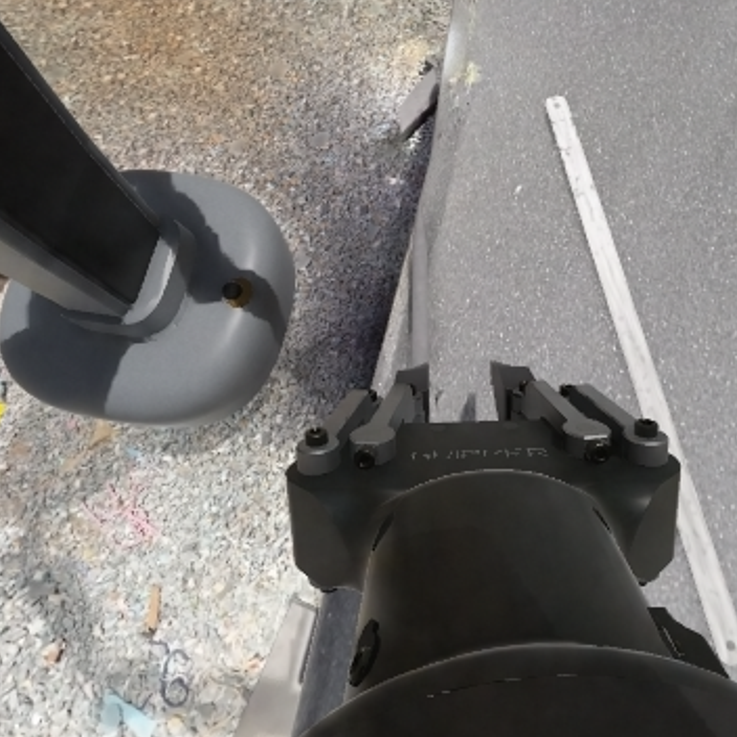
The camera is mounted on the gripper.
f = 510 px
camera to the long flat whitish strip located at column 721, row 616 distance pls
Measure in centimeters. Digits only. 21.7
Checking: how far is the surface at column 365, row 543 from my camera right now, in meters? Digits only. 0.106
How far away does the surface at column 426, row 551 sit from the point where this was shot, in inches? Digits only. 3.1
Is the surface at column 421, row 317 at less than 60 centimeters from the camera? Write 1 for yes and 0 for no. 1
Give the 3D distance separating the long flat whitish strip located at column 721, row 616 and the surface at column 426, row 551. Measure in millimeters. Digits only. 219
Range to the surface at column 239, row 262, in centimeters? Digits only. 106.7
